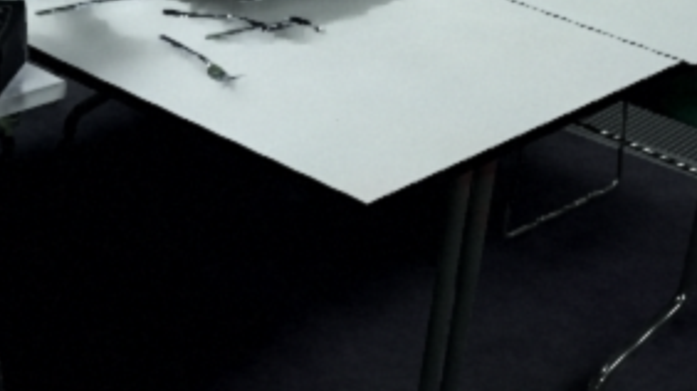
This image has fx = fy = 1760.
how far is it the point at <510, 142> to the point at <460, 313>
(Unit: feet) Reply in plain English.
About 1.2ft.
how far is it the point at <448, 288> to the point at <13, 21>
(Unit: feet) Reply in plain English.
About 2.4ft.
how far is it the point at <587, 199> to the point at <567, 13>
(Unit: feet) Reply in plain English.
About 3.8ft.
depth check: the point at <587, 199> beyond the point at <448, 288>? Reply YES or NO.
YES
